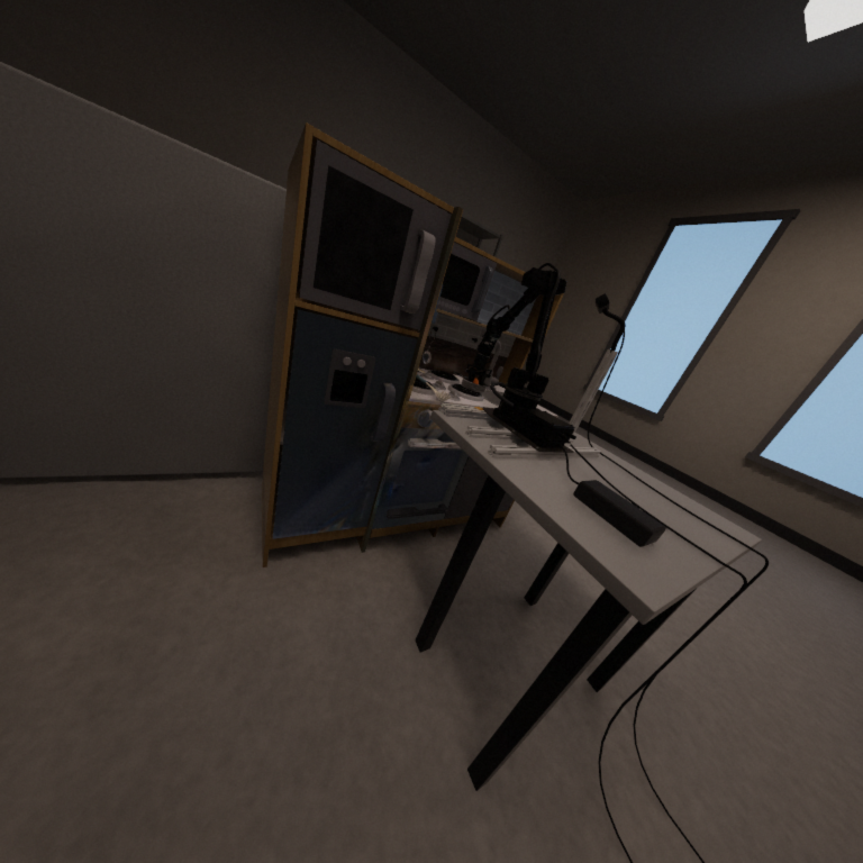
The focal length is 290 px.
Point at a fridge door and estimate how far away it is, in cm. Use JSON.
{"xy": [319, 470], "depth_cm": 80.8}
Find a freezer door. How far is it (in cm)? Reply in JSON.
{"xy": [359, 248], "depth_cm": 59.9}
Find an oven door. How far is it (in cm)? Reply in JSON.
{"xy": [417, 497], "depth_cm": 104.7}
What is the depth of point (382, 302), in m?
0.672
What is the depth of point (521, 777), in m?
0.632
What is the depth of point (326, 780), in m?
0.548
